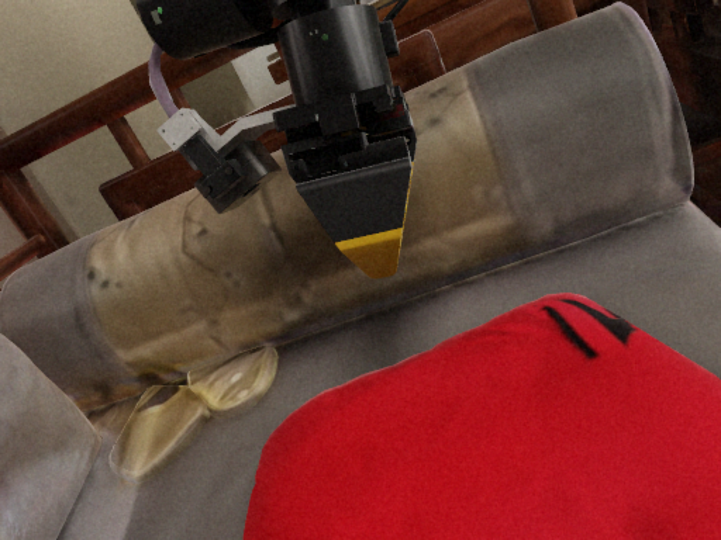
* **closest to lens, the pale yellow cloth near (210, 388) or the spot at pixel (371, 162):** The spot at pixel (371, 162)
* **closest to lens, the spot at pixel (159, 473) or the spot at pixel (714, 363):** The spot at pixel (714, 363)
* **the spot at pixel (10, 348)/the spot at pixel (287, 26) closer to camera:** The spot at pixel (287, 26)
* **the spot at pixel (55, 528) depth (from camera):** 16 inches
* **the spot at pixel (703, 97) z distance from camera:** 37 inches
